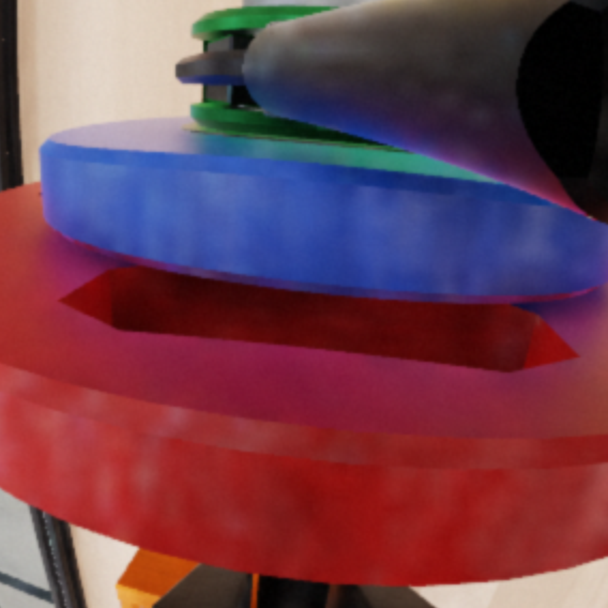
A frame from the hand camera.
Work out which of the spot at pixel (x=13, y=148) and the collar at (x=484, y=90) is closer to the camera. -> That's the collar at (x=484, y=90).
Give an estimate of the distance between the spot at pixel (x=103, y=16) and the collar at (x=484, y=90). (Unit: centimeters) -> That's roughly 29.9 centimeters.
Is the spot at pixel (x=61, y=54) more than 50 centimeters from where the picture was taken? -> no
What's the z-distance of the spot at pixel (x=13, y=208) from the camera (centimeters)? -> It's 6.5 centimeters away.
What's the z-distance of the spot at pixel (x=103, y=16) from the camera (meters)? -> 0.262 meters from the camera.
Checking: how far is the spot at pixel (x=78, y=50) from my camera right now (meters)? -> Roughly 0.271 meters.
